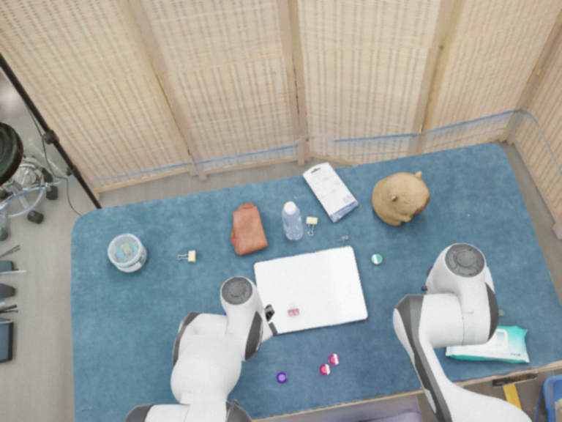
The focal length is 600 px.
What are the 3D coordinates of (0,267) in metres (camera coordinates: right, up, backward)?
(-1.241, -0.251, -2.647)

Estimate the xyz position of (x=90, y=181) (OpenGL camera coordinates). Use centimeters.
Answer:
(-84.5, 13.1, -265.3)

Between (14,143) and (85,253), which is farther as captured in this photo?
(14,143)

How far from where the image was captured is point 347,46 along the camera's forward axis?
2.008 meters

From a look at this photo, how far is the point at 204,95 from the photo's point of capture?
87.94 inches

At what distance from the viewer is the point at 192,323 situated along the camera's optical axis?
1.305 metres

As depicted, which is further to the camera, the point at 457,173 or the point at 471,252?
the point at 457,173

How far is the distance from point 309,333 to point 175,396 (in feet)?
2.414

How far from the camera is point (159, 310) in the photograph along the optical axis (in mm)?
1745

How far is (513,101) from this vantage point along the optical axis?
2444 millimetres

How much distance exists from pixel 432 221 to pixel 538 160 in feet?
3.213

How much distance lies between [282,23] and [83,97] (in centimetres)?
77.3

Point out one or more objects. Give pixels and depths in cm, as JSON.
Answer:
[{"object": "brown capybara plush", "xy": [410, 190], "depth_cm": 164.7}, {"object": "white flat package", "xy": [337, 208], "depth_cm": 182.2}, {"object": "stool", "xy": [12, 159], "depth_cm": 241.0}]

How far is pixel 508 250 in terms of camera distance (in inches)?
68.34

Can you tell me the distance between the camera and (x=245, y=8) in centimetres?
187.2

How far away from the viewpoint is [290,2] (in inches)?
74.62

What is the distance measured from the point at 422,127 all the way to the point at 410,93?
0.678ft

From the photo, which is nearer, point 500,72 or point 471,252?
point 471,252
